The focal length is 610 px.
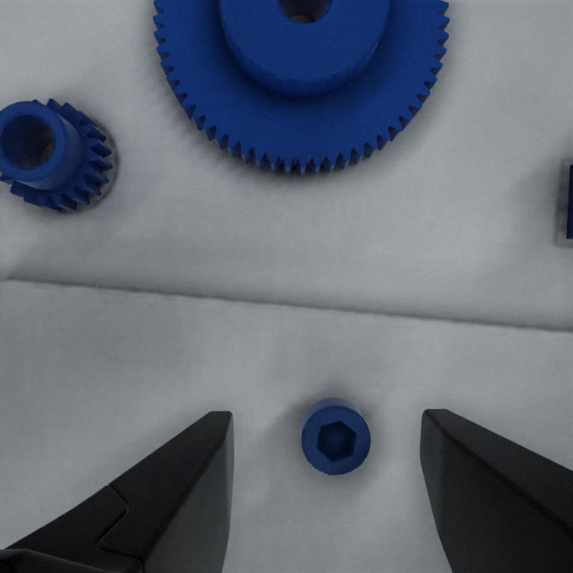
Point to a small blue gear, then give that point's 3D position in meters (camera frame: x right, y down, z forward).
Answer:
(60, 183), at (-0.046, -0.021, 0.126)

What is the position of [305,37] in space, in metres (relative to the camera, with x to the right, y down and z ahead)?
(0.004, -0.048, 0.119)

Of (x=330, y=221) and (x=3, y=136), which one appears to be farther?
(x=330, y=221)

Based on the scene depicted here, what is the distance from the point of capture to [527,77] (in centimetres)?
14.0

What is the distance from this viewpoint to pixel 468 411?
0.127 metres

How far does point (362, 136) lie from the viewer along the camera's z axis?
13.0cm

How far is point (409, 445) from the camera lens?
0.126m

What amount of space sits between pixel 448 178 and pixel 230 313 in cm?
5.9

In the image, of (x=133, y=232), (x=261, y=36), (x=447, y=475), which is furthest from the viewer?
(x=133, y=232)

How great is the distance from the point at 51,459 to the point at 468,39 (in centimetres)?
12.9

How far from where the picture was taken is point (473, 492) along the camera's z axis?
0.085m

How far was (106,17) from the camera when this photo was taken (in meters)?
0.139

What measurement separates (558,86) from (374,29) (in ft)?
0.163

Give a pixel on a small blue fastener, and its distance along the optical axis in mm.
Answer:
[349,442], 116 mm

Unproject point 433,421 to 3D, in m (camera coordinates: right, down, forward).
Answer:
(0.024, 0.022, 0.101)

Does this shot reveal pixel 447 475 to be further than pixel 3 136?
No

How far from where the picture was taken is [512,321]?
0.140 meters

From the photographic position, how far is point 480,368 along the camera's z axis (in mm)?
127
